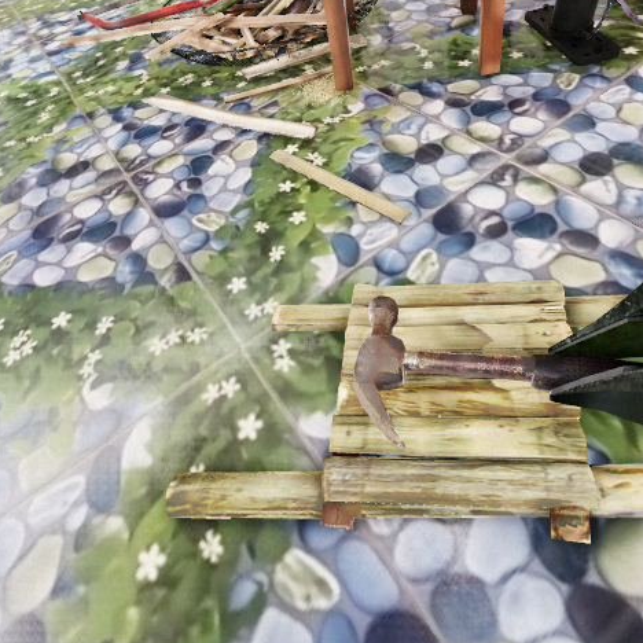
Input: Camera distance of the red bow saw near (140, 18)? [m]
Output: ~0.826 m
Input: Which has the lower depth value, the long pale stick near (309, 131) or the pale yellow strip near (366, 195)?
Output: the pale yellow strip
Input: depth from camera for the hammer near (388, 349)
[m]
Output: ~0.268 m
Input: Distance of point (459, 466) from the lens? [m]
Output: ~0.268 m
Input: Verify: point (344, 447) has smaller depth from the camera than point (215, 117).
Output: yep
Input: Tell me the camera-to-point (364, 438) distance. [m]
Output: ~0.292 m
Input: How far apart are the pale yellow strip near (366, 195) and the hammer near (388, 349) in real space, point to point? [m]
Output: ~0.263 m
